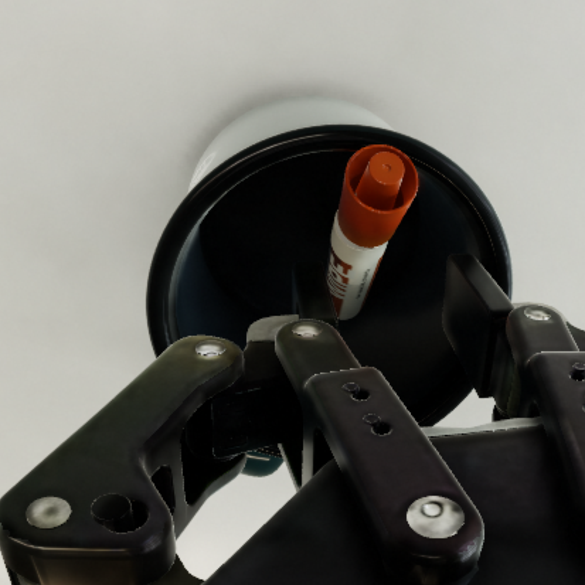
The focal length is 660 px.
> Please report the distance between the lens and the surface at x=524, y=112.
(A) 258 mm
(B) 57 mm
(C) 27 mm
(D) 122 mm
(A)
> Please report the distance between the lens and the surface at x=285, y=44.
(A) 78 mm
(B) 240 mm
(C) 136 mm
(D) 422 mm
(B)
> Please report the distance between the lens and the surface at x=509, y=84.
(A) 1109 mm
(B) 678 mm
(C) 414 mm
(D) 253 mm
(D)
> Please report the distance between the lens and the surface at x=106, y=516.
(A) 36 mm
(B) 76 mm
(B)
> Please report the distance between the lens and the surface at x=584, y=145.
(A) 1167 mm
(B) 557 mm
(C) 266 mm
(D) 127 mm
(C)
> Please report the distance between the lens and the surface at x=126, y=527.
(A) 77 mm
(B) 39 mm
(A)
